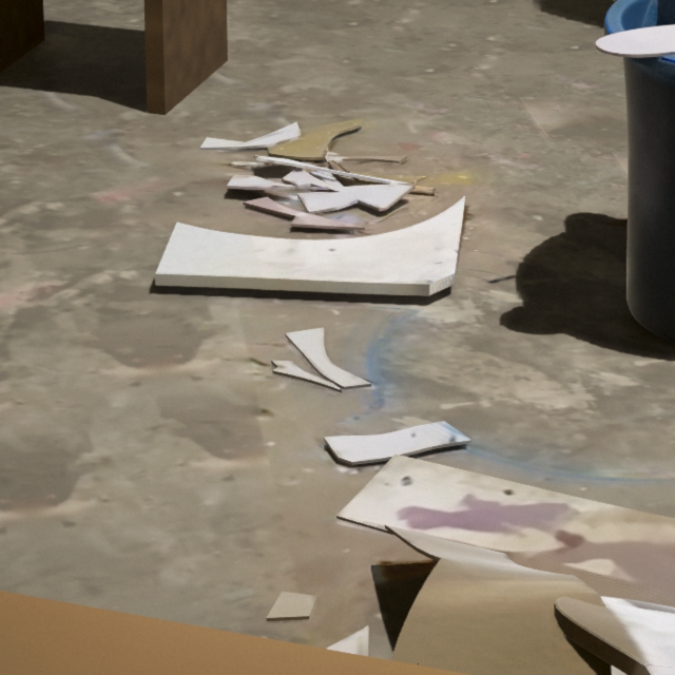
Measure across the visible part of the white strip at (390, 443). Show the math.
Actual span ≈ 11.5 cm
Edges: (332, 451), (463, 434)
Span in the image = sqrt((463 - 332)^2 + (451 - 434)^2) = 132 px
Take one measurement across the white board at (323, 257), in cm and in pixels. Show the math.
Actual span ≈ 29.8 cm
Edges: (156, 272), (459, 245)
Span in the image = sqrt((459 - 156)^2 + (272 - 245)^2) = 304 px
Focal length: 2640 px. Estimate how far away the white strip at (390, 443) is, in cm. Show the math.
Distance = focal length * actual span / span in the image = 2640 * 11.5 / 132 = 230.0 cm
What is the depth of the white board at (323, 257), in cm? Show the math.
Distance = focal length * actual span / span in the image = 2640 * 29.8 / 304 = 258.8 cm
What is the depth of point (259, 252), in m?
2.560
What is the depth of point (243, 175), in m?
2.776
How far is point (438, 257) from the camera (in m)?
2.547
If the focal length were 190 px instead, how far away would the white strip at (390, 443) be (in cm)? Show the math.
Distance = focal length * actual span / span in the image = 190 * 11.5 / 132 = 16.6 cm
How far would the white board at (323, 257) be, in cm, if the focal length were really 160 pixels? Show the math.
Distance = focal length * actual span / span in the image = 160 * 29.8 / 304 = 15.7 cm
